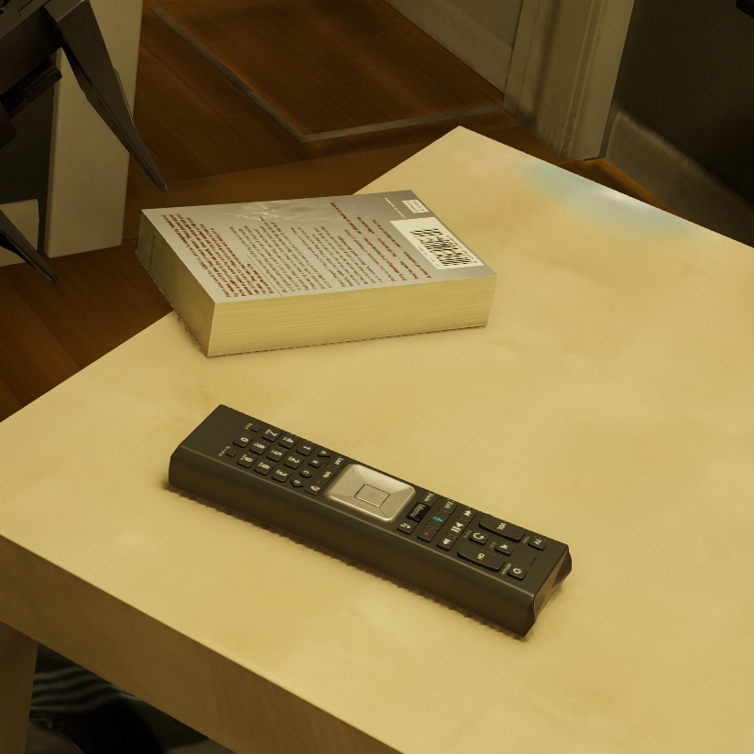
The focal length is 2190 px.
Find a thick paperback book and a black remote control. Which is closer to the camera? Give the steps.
Thick paperback book: at (214, 255), depth ≈ 117.4 cm
Black remote control: at (442, 562), depth ≈ 99.4 cm
Depths: 99.4 < 117.4
Answer: black remote control
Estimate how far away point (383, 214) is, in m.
1.246
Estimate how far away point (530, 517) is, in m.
1.075
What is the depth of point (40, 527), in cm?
100.6
